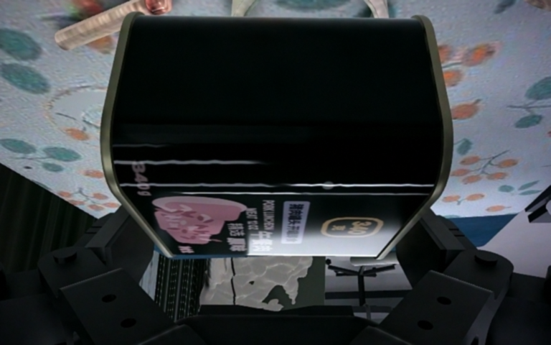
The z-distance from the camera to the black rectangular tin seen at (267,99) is 0.106m.
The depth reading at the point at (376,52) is 0.112m.
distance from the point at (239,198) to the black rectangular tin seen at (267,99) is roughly 0.027m
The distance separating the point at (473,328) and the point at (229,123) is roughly 0.066m.
